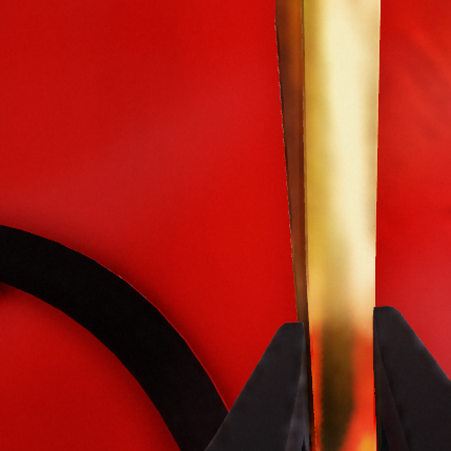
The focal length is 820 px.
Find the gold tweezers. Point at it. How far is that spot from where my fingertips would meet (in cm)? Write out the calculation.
Where the fingertips would meet: pixel (340, 350), depth ≈ 11.4 cm
Gold tweezers: pixel (318, 85), depth ≈ 12.4 cm
Forward = object depth − fingertip depth = 12.4 − 11.4 = 1.0 cm
Right of the fingertips ≈ -0.3 cm
Down from the fingertips ≈ -3.8 cm
Distance = √(forward² + right² + down²) = √(1.0² + (-0.3)² + (-3.8)²) = 3.9 cm
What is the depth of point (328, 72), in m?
0.124
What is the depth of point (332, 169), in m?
0.121
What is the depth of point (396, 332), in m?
0.099
